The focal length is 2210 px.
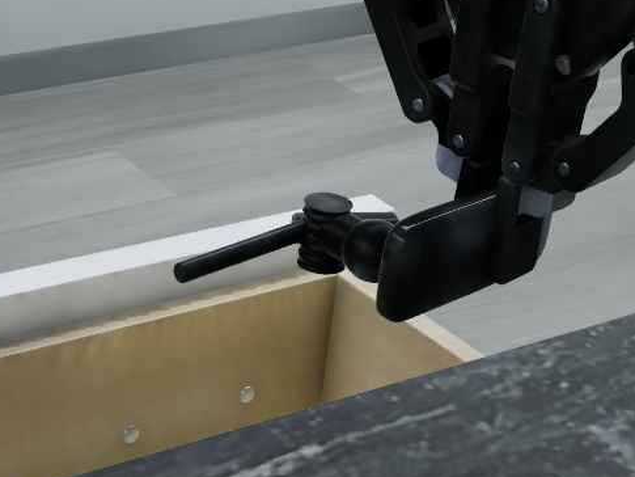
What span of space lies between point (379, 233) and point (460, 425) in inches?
3.64

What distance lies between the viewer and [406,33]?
2.376 feet

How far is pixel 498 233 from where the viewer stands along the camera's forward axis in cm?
72.3

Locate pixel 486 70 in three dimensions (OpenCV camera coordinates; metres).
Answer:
(0.054, -0.054, 0.705)

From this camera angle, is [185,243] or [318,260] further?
[185,243]

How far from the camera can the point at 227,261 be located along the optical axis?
71.1 centimetres

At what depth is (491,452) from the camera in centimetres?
75.7

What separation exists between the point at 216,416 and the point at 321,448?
0.897 feet

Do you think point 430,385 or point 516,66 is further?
point 430,385

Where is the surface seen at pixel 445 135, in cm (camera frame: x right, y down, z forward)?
(4.2, -3.4, 73.0)

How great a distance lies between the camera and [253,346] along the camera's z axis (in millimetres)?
1011

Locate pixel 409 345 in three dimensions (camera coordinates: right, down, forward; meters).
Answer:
(0.041, 0.048, 0.994)

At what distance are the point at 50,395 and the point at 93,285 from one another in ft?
0.166

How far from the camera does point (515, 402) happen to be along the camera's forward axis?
2.594ft

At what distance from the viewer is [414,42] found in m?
0.726

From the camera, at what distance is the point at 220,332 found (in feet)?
3.261

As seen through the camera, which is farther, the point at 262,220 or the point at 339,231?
the point at 262,220

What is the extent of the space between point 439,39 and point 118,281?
267mm

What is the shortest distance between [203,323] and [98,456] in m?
0.075

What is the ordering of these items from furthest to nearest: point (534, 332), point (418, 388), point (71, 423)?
point (534, 332) → point (71, 423) → point (418, 388)

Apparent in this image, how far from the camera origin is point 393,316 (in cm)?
70.3

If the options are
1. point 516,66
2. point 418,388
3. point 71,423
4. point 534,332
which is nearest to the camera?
point 516,66

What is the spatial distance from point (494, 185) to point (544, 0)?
0.076m
